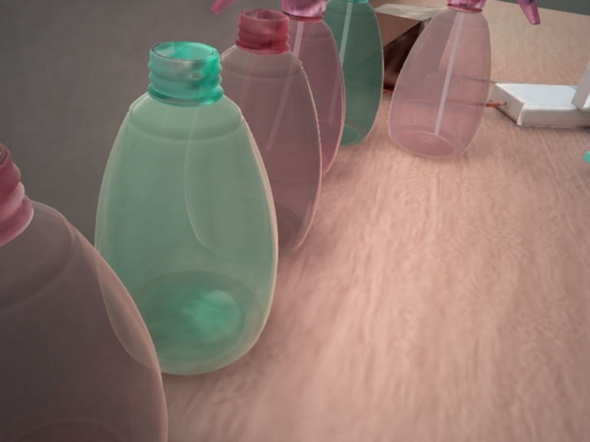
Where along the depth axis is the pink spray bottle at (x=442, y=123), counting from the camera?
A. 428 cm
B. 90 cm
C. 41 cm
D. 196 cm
C. 41 cm
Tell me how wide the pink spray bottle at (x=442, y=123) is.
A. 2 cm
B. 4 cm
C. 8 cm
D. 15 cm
C. 8 cm
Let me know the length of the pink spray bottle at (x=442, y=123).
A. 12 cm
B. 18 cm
A. 12 cm
